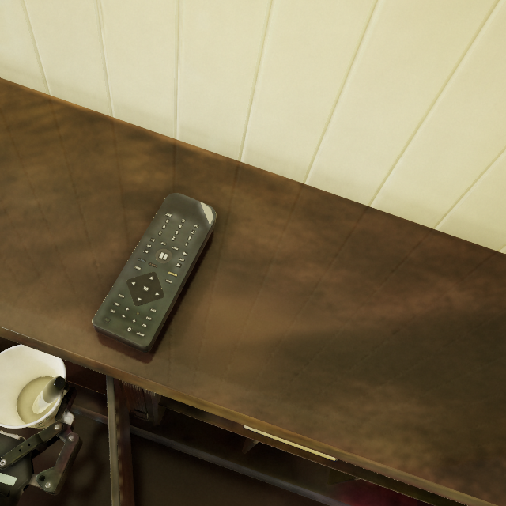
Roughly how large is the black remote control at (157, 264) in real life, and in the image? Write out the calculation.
True size ≈ 16.0 cm
Edges: (117, 342), (192, 198)
Apparent size = √((192 - 117)² + (342 - 198)²) = 162 px
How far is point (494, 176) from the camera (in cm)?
51.3
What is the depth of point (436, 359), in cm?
49.7
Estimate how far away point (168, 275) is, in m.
0.467
